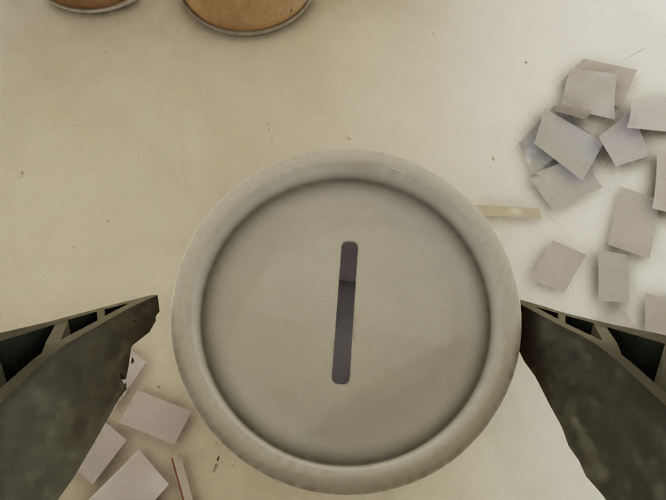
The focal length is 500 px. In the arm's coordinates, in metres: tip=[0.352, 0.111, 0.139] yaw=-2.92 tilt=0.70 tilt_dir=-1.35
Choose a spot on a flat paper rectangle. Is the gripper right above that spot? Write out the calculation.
Flat paper rectangle: pixel (142, 418)
Spot straight below the gripper: (330, 351)
Gap right in the picture ~ -0.071 m
Gap up in the picture ~ -0.026 m
Picture right, in the arm's axes = (cos(yaw), sin(yaw)) = (cos(-2.92), sin(-2.92)) = (-0.976, -0.220)
Picture up, in the arm's axes = (-sin(yaw), cos(yaw)) = (0.220, -0.976)
Move = gap right * picture right + gap up * picture up = -0.071 * (-0.976, -0.220) + (-0.026) * (0.220, -0.976) = (0.064, 0.041) m
Goal = tip + move = (0.352, 0.111) + (0.064, 0.041) = (0.416, 0.152) m
Length of the move = sqrt(0.064**2 + 0.041**2) = 0.076 m
Lined up (within 0.02 m)? 0.076 >= 0.02, so no
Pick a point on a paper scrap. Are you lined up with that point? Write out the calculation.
Paper scrap: pixel (616, 284)
Spot straight below the gripper: (330, 351)
Gap right in the picture ~ 0.120 m
Gap up in the picture ~ 0.029 m
Picture right, in the arm's axes = (cos(yaw), sin(yaw)) = (cos(-2.92), sin(-2.92)) = (-0.976, -0.220)
Picture up, in the arm's axes = (-sin(yaw), cos(yaw)) = (0.220, -0.976)
Move = gap right * picture right + gap up * picture up = 0.120 * (-0.976, -0.220) + 0.029 * (0.220, -0.976) = (-0.111, -0.055) m
Goal = tip + move = (0.352, 0.111) + (-0.111, -0.055) = (0.241, 0.056) m
Length of the move = sqrt((-0.111)**2 + (-0.055)**2) = 0.124 m
Lined up (within 0.02 m)? 0.124 >= 0.02, so no
